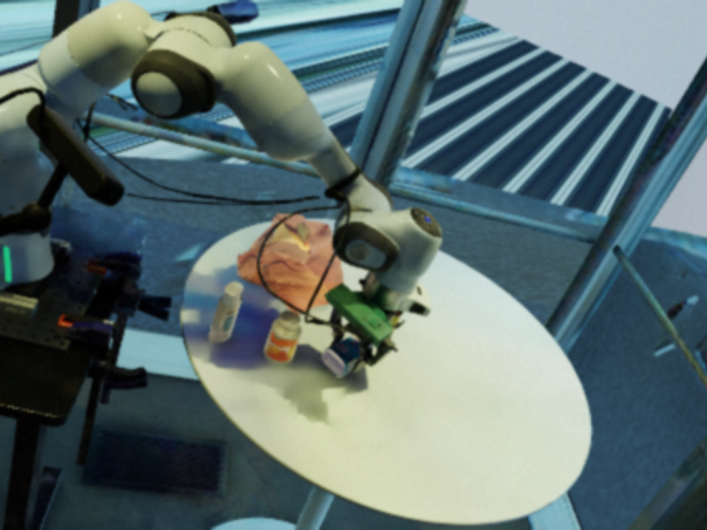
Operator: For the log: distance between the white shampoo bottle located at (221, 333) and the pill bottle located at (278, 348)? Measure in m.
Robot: Roughly 0.11 metres
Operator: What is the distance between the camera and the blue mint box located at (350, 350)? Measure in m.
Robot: Roughly 1.44 metres
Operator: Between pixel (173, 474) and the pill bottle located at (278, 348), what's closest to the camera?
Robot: The pill bottle located at (278, 348)
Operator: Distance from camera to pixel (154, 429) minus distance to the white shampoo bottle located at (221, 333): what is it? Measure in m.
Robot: Roughly 1.15 metres
